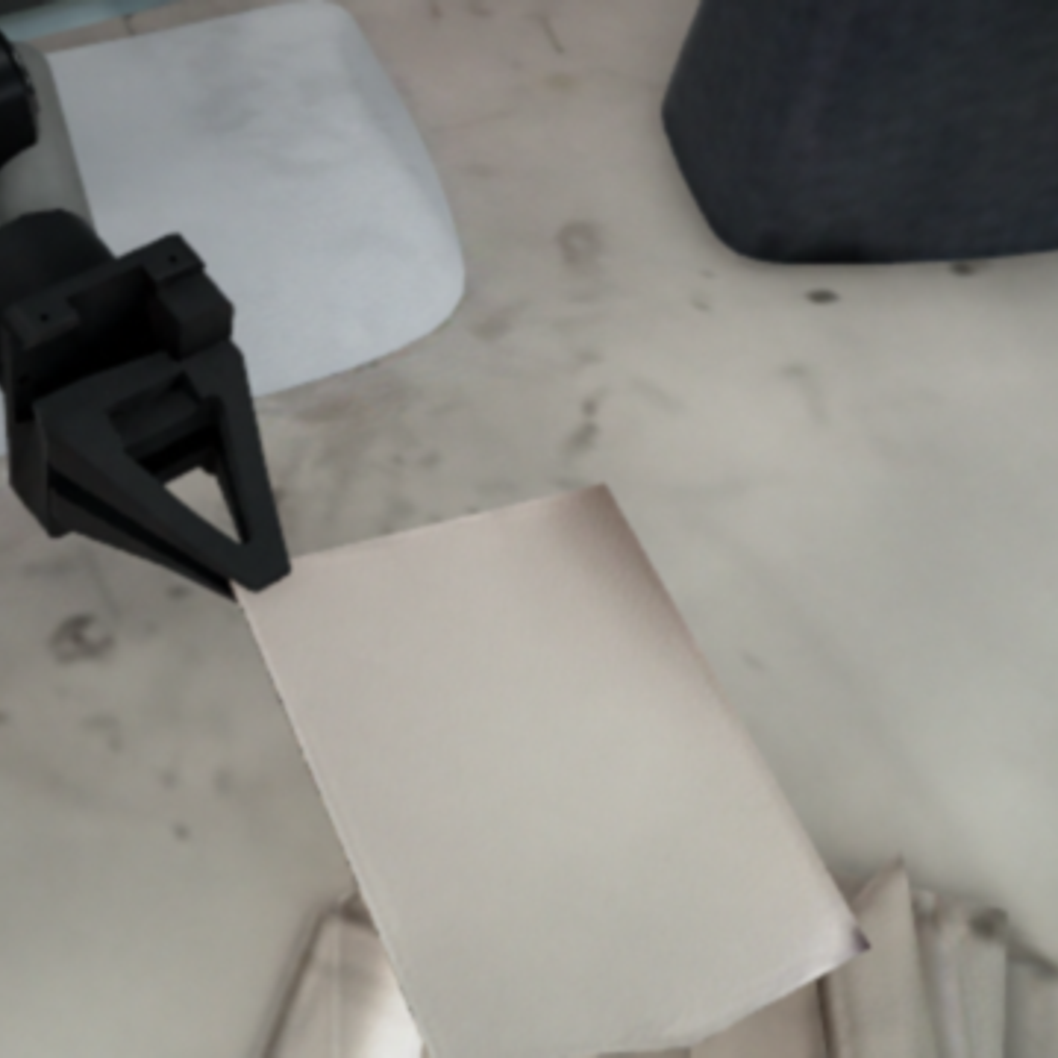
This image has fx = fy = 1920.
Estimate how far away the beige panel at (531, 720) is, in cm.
60.8
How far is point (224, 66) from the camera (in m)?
0.865
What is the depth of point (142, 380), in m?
0.600
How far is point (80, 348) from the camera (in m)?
0.608
